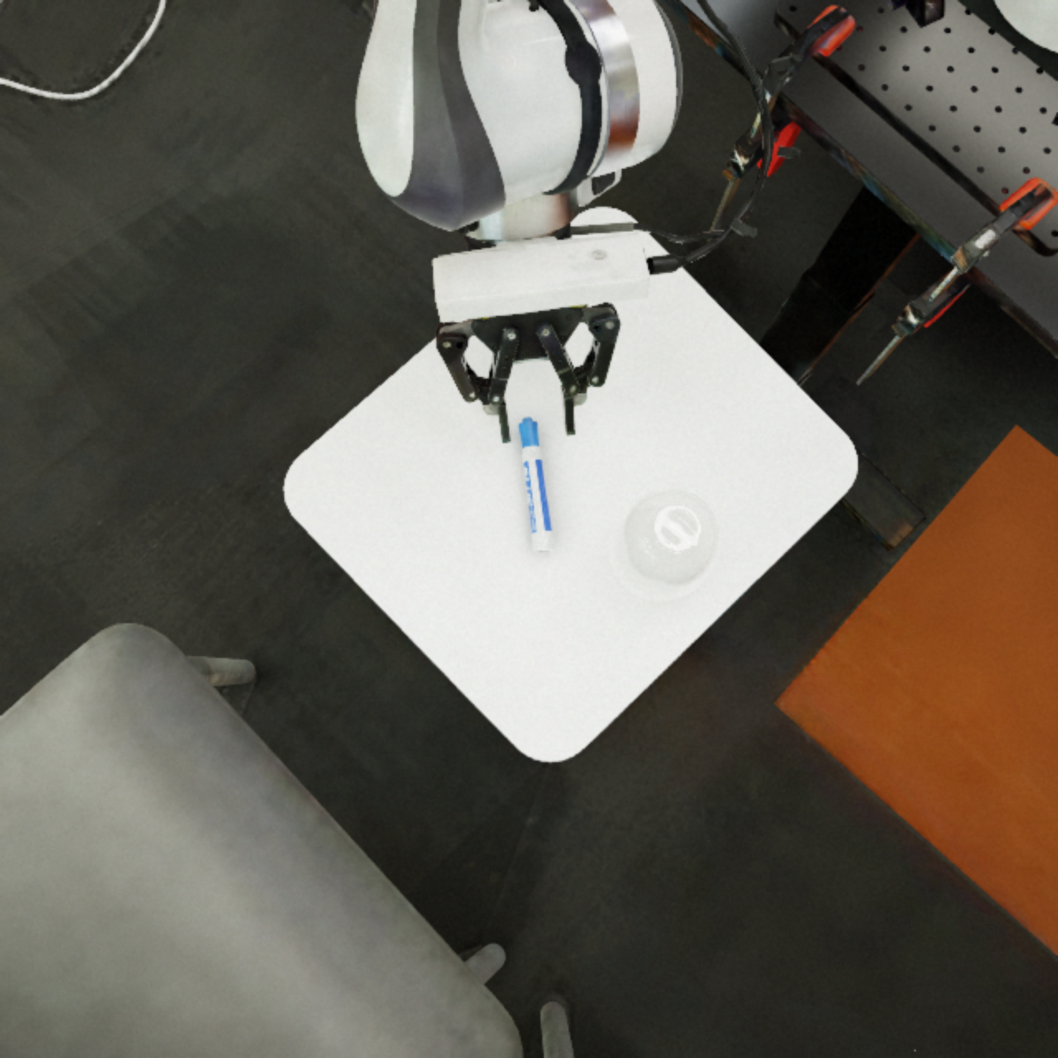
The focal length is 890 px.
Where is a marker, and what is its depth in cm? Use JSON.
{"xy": [529, 458], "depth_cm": 77.7}
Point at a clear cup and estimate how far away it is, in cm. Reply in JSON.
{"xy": [647, 561], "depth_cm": 67.0}
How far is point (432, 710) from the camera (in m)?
1.37
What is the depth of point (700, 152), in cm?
154.8
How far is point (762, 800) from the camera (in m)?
1.34
